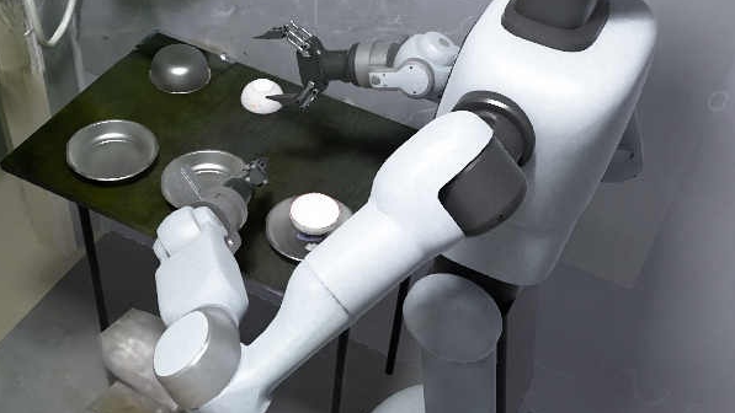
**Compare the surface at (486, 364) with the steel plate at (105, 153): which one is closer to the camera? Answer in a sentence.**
It's the surface at (486, 364).

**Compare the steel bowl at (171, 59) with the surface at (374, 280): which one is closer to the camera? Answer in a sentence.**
It's the surface at (374, 280).

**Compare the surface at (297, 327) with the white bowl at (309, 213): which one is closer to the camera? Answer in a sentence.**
It's the surface at (297, 327).

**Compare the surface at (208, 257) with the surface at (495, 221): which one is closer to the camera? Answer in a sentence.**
It's the surface at (495, 221).

